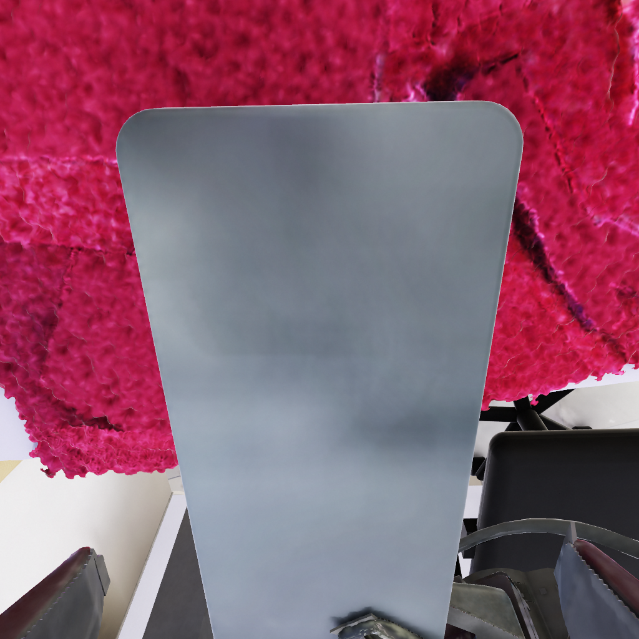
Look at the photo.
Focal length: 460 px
Estimate depth: the point at [68, 316]. Reply in plain English.
Answer: By my estimate, the point at [68, 316] is 16.5 cm from the camera.
So is the point at [125, 219] further from the camera than 20 cm, would you say? (Y/N)
Answer: N
What's the depth of the point at [369, 174] in this frame? Reply in plain English.
Answer: The estimated depth of the point at [369, 174] from the camera is 8.1 cm.
The point at [267, 166] is less than 20 cm from camera, true? (Y/N)
Answer: Y
From the camera, how far is the point at [78, 397]? Reply in plain English.
Answer: The point at [78, 397] lies at roughly 17.9 cm from the camera.
